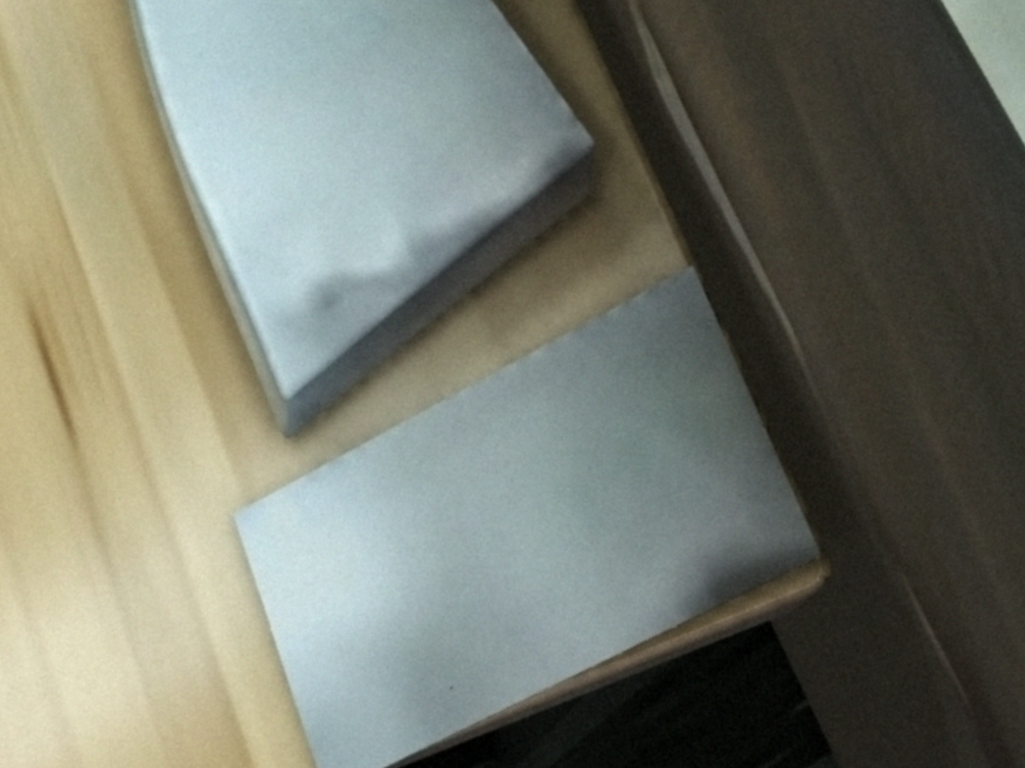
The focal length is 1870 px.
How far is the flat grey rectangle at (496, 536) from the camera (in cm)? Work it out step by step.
Real size ≈ 19.1 cm
Opposite edges: (275, 644), (757, 410)
Apparent size = √((757 - 275)² + (644 - 410)²) = 536 px
Distance = focal length · real size / apparent size = 1870 · 19.1 / 536 = 66.6 cm
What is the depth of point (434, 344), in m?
0.687
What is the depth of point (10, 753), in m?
0.627
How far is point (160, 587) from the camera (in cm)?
65.0
